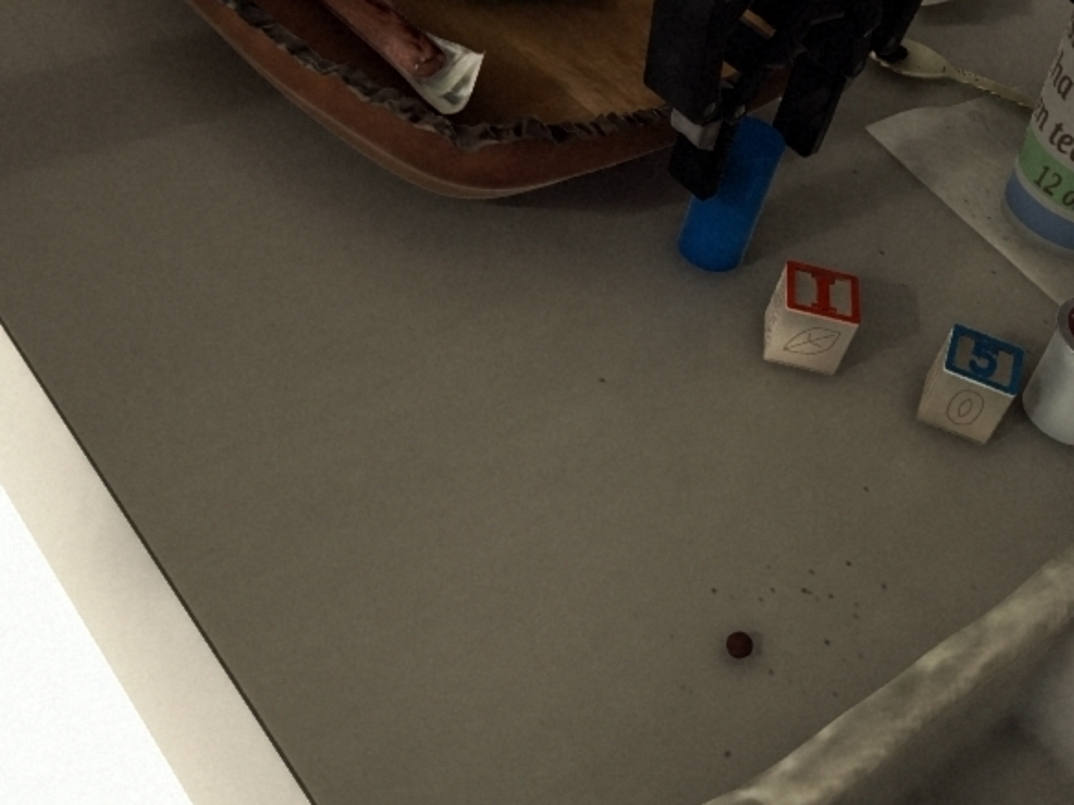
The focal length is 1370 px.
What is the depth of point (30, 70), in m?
0.573
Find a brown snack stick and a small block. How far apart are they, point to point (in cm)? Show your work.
Brown snack stick: pixel (412, 56), depth ≈ 57.8 cm
Small block: pixel (979, 368), depth ≈ 53.0 cm
Offset across the image ≈ 26.2 cm
Depth offset = 57.8 − 53.0 = 4.8 cm
Distance = √(offset across the image² + depth offset²) = √(26.2² + 4.8²) = 26.6 cm
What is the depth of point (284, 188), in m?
0.558
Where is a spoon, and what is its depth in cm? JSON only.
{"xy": [925, 63], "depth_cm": 73.1}
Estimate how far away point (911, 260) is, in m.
0.619
